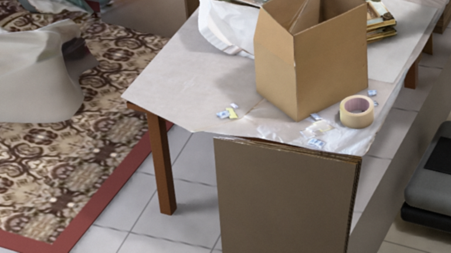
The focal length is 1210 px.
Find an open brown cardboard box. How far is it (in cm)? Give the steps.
Position in the image: (299, 43)
Opposite edges: (253, 49), (367, 49)
Apparent size = 367 − 253 = 114 px
Actual size ≈ 35.5 cm
Distance from the camera = focal length × actual size ÷ apparent size = 1210 × 35.5 ÷ 114 = 376.8 cm
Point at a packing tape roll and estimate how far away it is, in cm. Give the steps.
Position in the image: (348, 122)
Opposite edges: (340, 112), (374, 112)
Apparent size = 374 − 340 = 34 px
Actual size ≈ 10.3 cm
Distance from the camera = focal length × actual size ÷ apparent size = 1210 × 10.3 ÷ 34 = 366.6 cm
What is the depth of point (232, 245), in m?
3.91
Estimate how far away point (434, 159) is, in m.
4.46
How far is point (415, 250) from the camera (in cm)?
434.9
